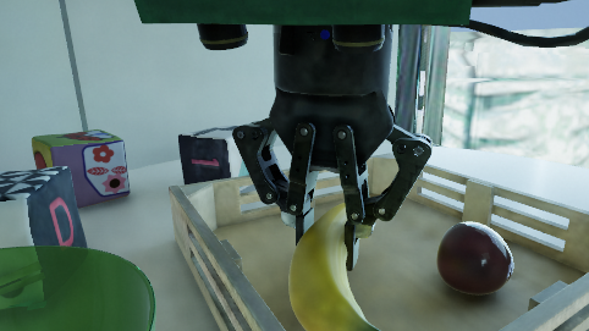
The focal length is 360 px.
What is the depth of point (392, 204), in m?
0.232
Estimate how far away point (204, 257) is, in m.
0.255
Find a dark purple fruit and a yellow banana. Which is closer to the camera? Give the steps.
Dark purple fruit: at (460, 261), depth ≈ 25.7 cm
Yellow banana: at (326, 281), depth ≈ 19.8 cm
Depths: 19.8 < 25.7
Closer: yellow banana
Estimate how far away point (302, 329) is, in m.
0.230
